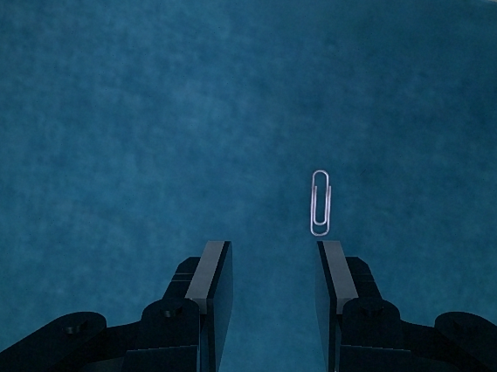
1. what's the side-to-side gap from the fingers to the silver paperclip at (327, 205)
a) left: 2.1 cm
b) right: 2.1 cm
b)
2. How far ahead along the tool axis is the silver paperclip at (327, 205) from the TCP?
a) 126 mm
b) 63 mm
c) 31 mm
b)
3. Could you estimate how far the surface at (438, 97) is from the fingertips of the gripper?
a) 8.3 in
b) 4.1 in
b)
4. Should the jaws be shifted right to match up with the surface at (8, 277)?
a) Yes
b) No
b)
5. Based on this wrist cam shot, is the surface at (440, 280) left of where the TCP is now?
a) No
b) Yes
a)
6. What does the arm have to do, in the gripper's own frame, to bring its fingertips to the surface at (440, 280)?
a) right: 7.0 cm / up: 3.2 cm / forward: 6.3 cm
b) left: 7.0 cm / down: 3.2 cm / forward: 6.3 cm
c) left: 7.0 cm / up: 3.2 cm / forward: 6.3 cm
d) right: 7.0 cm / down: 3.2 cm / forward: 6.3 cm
d)
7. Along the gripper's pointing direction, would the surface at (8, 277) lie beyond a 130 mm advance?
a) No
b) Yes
a)
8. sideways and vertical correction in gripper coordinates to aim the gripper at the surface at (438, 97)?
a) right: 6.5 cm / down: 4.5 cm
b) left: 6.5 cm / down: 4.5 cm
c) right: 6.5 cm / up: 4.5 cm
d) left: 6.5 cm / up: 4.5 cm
c)
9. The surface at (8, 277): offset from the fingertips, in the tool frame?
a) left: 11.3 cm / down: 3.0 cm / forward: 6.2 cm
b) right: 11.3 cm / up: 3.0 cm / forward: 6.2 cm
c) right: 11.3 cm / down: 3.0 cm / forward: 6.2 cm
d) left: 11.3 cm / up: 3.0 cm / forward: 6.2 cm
a)
